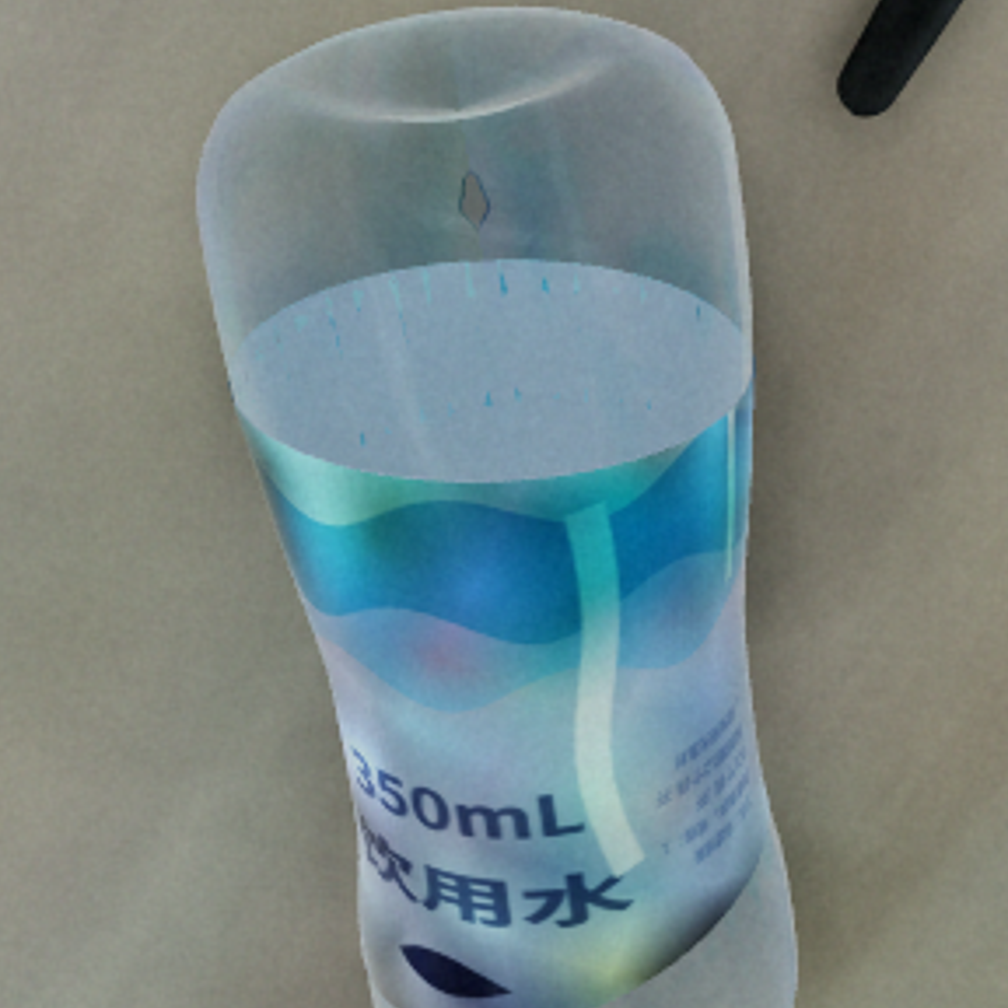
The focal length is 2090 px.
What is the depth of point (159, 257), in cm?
24.7
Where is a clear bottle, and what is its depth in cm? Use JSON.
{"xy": [547, 463], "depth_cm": 20.4}
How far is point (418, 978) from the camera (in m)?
0.248
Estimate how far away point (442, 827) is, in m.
0.234
